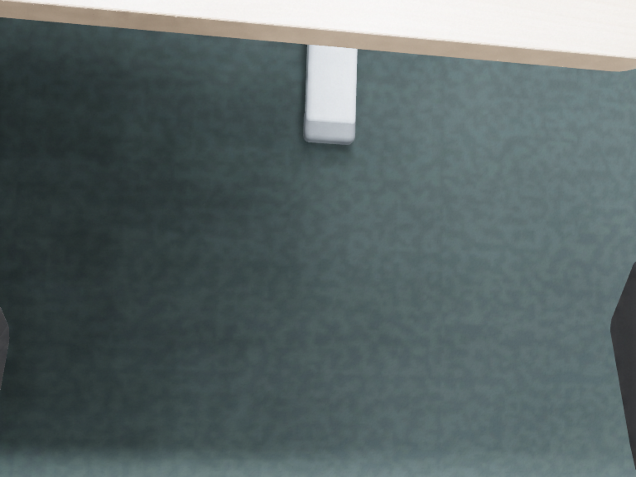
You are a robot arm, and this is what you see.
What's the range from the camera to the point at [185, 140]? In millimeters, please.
905 millimeters

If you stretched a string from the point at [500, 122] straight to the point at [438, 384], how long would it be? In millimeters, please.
339 millimeters

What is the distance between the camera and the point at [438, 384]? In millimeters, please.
919 millimeters

